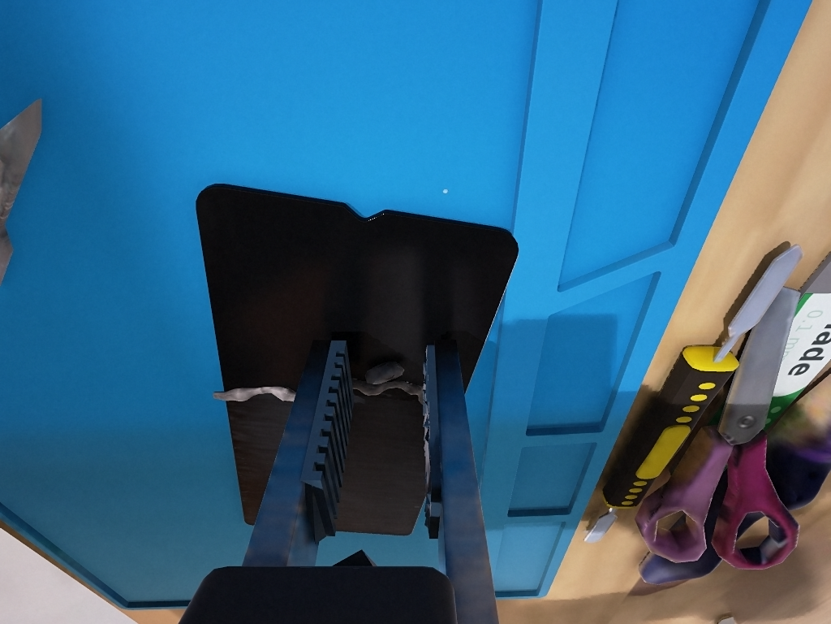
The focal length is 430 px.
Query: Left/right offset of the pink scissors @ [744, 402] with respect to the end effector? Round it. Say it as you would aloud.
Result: Twelve centimetres right.
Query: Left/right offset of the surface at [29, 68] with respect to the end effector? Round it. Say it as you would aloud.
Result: Seven centimetres left.
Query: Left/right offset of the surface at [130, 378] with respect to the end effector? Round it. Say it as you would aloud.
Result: Eight centimetres left.
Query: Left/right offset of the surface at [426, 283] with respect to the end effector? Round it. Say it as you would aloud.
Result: One centimetre right.
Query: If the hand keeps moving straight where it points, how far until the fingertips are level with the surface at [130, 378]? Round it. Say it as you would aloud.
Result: One centimetre.
